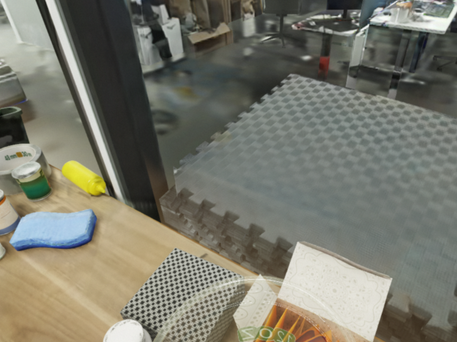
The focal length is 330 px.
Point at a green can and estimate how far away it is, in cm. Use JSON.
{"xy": [25, 176], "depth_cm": 57.6}
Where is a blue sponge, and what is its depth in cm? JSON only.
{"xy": [53, 230], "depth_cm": 52.6}
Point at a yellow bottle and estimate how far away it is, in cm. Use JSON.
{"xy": [81, 175], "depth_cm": 61.6}
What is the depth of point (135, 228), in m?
0.562
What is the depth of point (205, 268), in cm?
42.9
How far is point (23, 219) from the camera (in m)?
0.540
